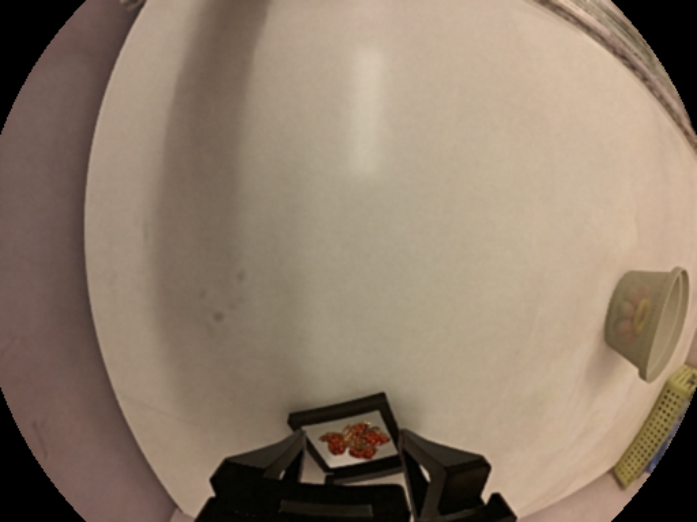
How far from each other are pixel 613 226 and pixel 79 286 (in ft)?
1.73

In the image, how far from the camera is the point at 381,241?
5.42 inches

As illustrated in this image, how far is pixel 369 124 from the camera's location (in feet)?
0.42

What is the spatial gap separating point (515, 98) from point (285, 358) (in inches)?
9.09

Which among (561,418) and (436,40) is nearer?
(436,40)

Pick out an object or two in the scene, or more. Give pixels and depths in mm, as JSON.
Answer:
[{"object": "plastic tub", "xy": [633, 288], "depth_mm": 118}, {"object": "orange red brooch", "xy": [354, 438], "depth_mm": 141}]

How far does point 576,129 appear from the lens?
12.3 centimetres

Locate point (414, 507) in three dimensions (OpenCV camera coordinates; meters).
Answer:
(0.035, 0.130, 0.086)

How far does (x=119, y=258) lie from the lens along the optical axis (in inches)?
5.50

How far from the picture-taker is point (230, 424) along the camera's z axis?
0.524 ft

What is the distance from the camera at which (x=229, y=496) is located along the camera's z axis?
0.06 meters

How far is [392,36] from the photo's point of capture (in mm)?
117

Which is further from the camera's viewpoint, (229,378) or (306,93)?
(229,378)

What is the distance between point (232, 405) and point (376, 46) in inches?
10.48

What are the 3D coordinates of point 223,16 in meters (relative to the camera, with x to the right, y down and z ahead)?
(-0.094, -0.184, 0.112)

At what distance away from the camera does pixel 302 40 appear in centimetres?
11.8

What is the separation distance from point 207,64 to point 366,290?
0.19 m

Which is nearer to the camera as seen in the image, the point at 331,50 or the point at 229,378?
the point at 331,50
